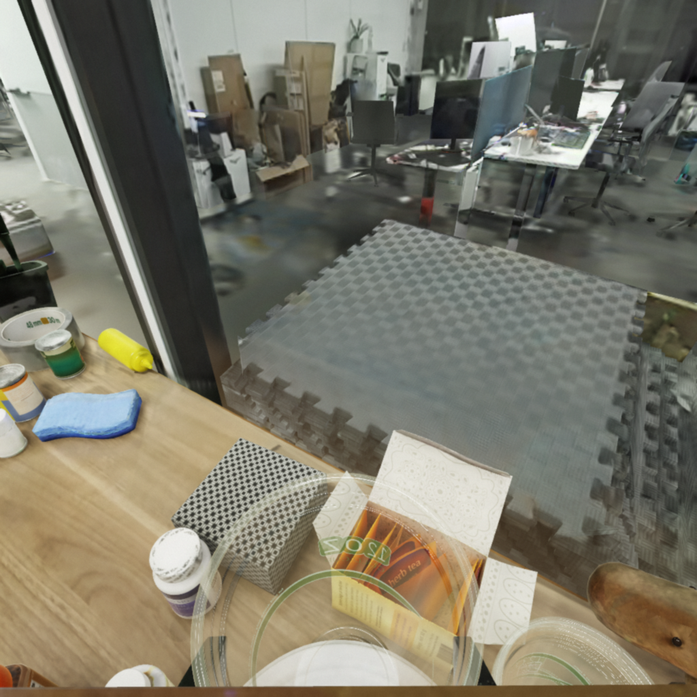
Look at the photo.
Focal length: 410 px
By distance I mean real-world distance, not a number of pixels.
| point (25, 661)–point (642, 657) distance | 52.4 cm. |
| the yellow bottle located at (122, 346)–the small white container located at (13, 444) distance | 18.1 cm. |
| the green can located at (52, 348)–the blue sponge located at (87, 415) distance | 13.0 cm. |
